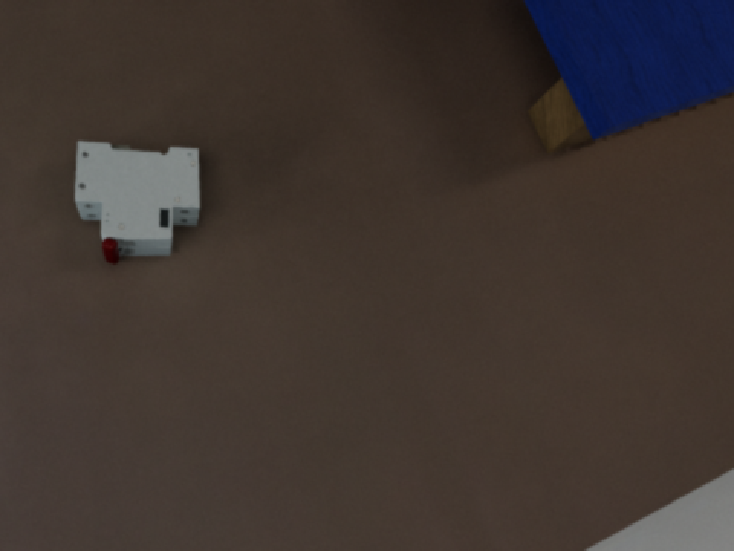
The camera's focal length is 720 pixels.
What's the distance from my viewpoint to the white circuit breaker at pixel (127,215)?
=> 17.7 inches from the camera.
What distance is the spot at (483,123) from the camera at?
=> Estimated at 23.0 inches.
what is distance of the spot at (369,196) to the camera
=> I'd say 21.3 inches.
distance from the spot at (188,241) to the white circuit breaker at pixel (127,215)?
=> Straight line: 2.1 inches.
